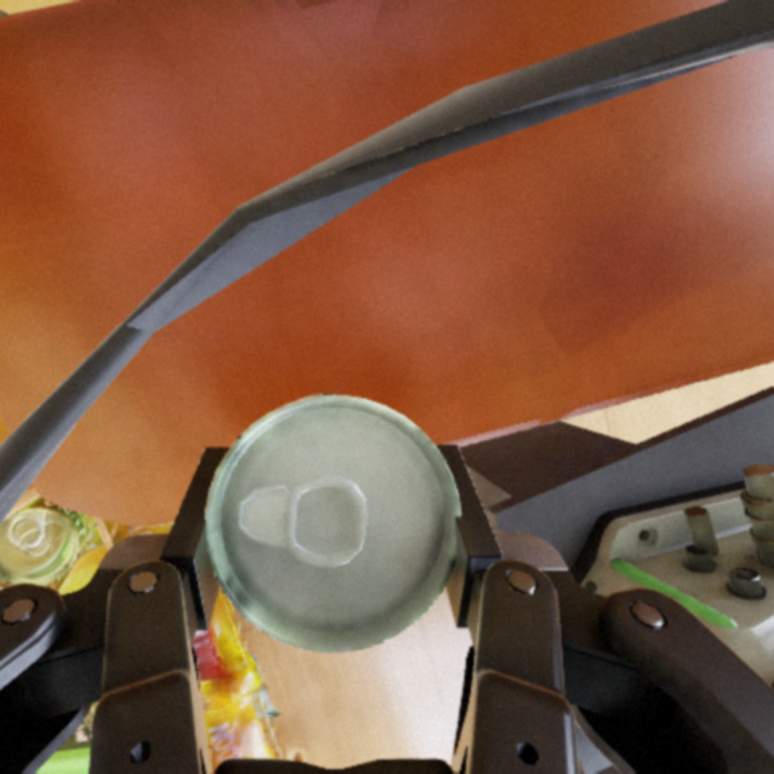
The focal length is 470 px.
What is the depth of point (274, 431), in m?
0.100
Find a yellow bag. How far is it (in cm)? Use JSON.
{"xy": [250, 676], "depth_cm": 59.6}
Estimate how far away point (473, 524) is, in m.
0.095
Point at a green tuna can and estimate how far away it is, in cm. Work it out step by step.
Position in the image: (345, 532)
Edges: (242, 615), (423, 433)
Size in pixels = √((423 - 242)² + (615 - 433)²) = 257 px
Physical size ≈ 5.3 cm
Distance = focal length · physical size / size in pixels = 470 · 5.3 / 257 = 9.7 cm
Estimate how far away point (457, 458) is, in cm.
11.5
